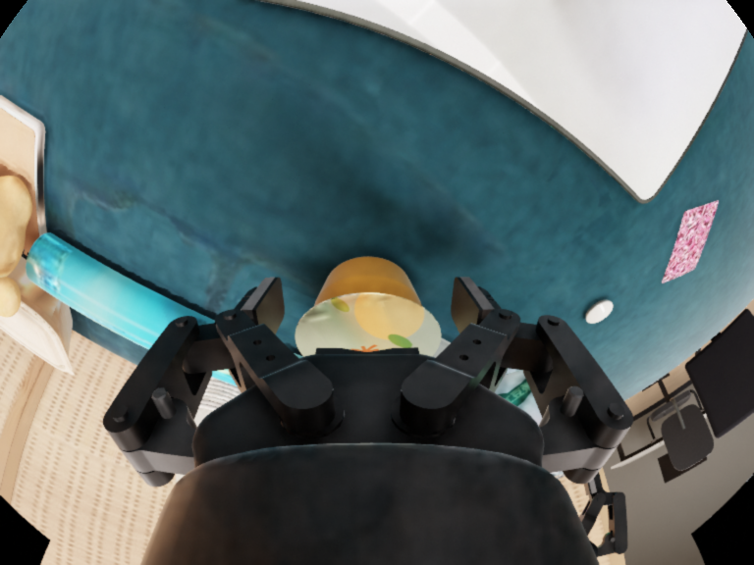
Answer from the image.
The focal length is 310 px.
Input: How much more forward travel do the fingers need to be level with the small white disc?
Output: 4.5 centimetres
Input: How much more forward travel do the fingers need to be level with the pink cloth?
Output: 1.7 centimetres
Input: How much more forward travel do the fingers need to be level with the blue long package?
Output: 1.2 centimetres
